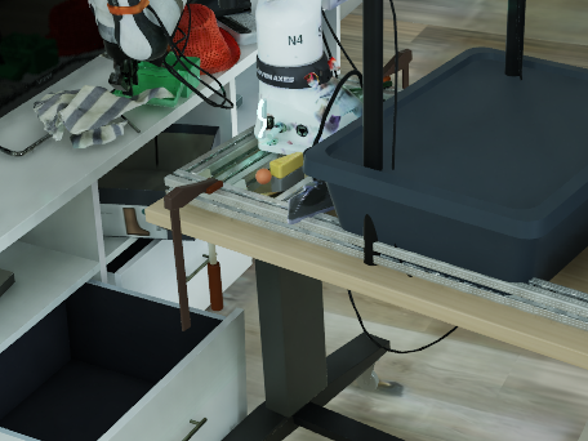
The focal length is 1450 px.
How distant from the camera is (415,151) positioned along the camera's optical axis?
2.160 meters

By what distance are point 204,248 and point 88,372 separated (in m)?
0.398

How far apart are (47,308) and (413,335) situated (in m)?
0.951

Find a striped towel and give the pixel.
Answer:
[93,102]

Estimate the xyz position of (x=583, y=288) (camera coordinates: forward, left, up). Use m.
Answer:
(2.097, -0.419, -0.098)

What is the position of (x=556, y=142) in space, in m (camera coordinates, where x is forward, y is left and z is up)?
(2.163, -0.392, 0.117)

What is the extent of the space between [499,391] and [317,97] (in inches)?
39.04

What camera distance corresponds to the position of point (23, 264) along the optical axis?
2.845 m

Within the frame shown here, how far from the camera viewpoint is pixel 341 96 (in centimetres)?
242.4

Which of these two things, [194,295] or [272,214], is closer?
[272,214]

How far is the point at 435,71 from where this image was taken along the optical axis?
7.876ft

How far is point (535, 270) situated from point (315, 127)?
52.3 centimetres

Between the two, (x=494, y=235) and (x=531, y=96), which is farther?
(x=531, y=96)

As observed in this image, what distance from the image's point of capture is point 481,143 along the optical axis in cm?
217.2

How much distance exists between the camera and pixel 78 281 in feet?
9.145

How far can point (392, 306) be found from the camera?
342.0 centimetres

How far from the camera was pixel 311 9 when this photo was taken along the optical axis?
2378 mm
